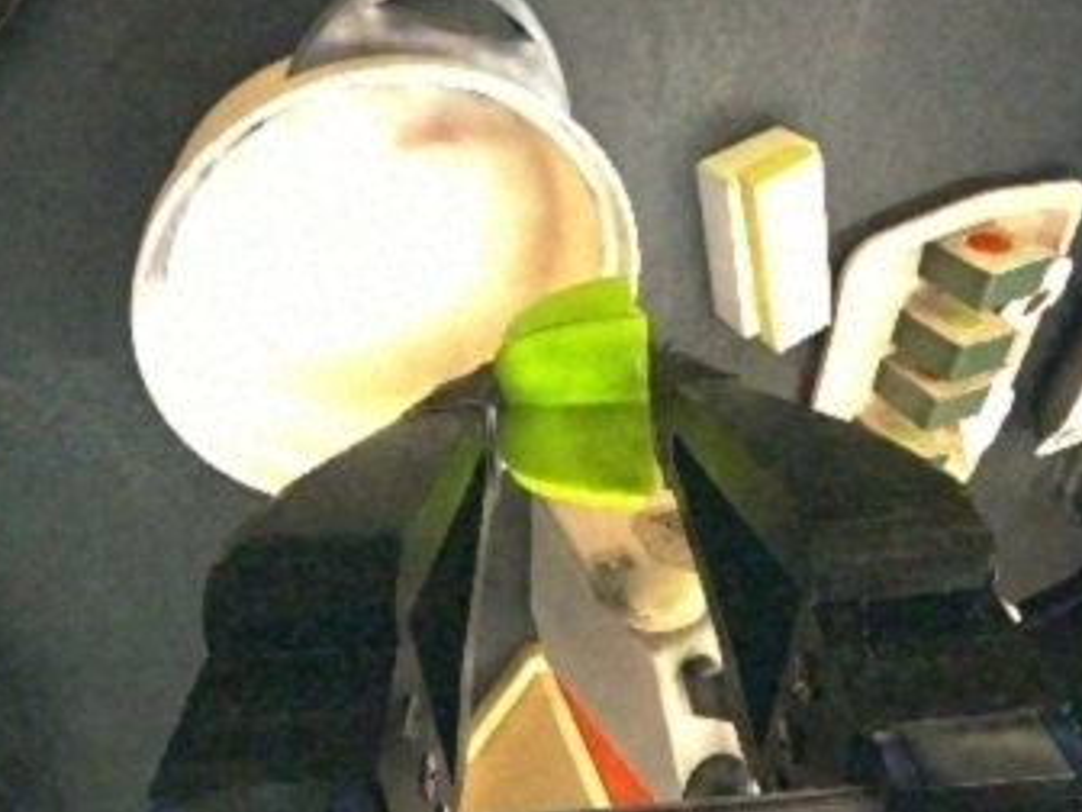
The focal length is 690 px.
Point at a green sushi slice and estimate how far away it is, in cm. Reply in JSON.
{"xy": [961, 330], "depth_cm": 31.7}
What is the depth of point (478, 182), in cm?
21.1
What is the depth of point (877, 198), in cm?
29.3
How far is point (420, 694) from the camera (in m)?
0.078
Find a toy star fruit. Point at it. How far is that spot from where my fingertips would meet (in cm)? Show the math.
Where the fingertips would meet: at (570, 365), depth ≈ 14.7 cm
Toy star fruit: at (558, 423), depth ≈ 12.5 cm
Forward = object depth − fingertip depth = 12.5 − 14.7 = -2.2 cm
Right of the fingertips ≈ -0.2 cm
Down from the fingertips ≈ 0.9 cm
Total distance = √(forward² + right² + down²) = √((-2.2)² + (-0.2)² + 0.9²) = 2.4 cm
